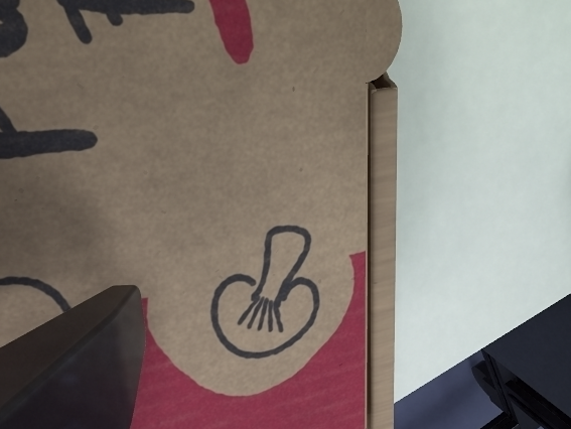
Give the 3D distance separating the surface at (516,163) and the surface at (230,132).
Somewhere around 11.3 cm.

Give the 3D distance separating the surface at (180,157) and the surface at (383,147).
Somewhere around 4.1 cm.

Give the 3D distance separating the surface at (327,276) and the surface at (208,167).
Somewhere around 3.4 cm.

Which is the more faraway one, the surface at (327,276) or the surface at (180,157)?
The surface at (327,276) is the more distant one.

How much distance separates the camera from the surface at (516,163)?
20.6 cm from the camera.

Find the depth of the surface at (383,147).
The depth is 13.9 cm.

the depth at the surface at (208,167)?
I'd estimate 12.3 cm.

